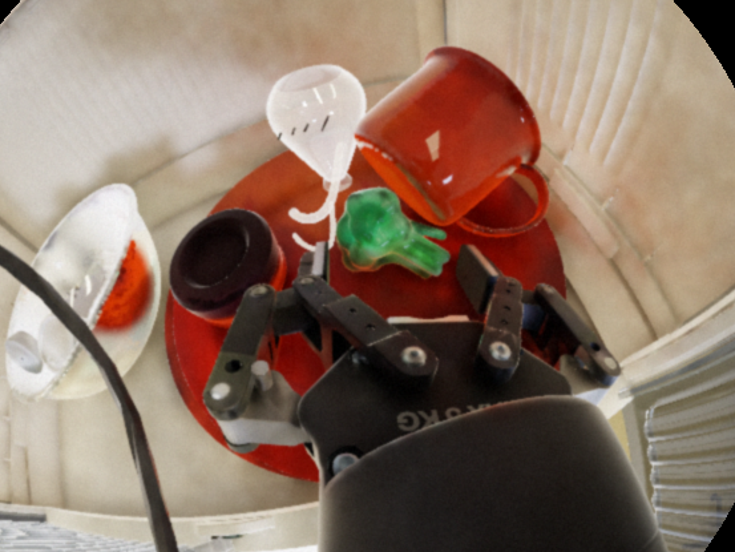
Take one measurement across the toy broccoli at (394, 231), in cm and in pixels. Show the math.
Actual size ≈ 5.8 cm
Edge pixels: (336, 225), (446, 237)
Apparent size = √((446 - 336)² + (237 - 225)²) = 111 px
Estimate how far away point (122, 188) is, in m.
0.176
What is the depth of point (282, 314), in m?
0.113
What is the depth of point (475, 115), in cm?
11.2
